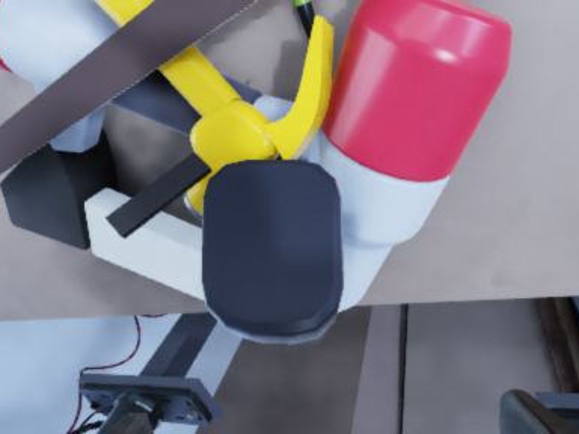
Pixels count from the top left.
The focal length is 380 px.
The estimated depth of the point at 312,226 from the camera is 15.6 centimeters.
The vector from the long brownish-grey ruler located at 95,88 to the point at 435,56 has a length of 17.3 centimeters.
The long brownish-grey ruler located at 95,88 has a depth from the camera of 20.9 centimeters.
The point at 563,107 sits 20.0 centimeters from the camera.
The distance of the point at 12,291 from the point at 398,100 is about 53.3 centimeters.
The camera depth at the point at 398,100 is 15.3 centimeters.
The photo places the point at 447,424 at a depth of 93.8 centimeters.
